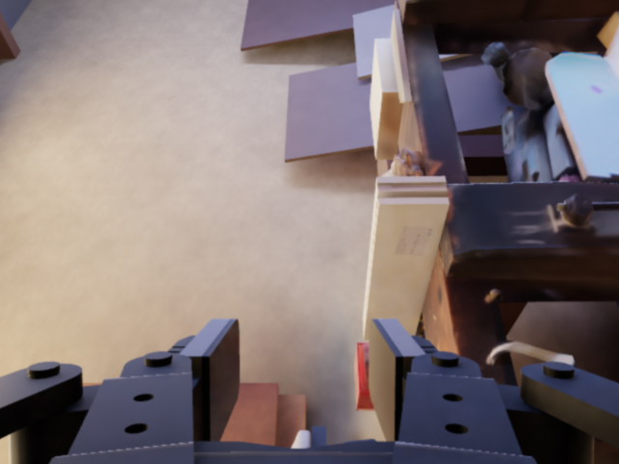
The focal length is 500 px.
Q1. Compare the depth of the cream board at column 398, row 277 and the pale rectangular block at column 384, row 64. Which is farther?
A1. The pale rectangular block.

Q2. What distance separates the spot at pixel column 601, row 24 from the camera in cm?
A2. Approx. 126.4 cm.

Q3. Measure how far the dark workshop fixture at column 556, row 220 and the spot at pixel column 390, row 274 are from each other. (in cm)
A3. Approx. 29.9 cm.

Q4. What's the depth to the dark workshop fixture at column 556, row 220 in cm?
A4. Approx. 80.7 cm.

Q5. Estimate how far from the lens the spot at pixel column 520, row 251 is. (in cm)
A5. Approx. 78.3 cm.

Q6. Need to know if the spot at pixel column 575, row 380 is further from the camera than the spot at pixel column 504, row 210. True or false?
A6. False.

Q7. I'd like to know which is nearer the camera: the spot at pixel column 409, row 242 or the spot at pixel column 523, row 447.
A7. The spot at pixel column 523, row 447.

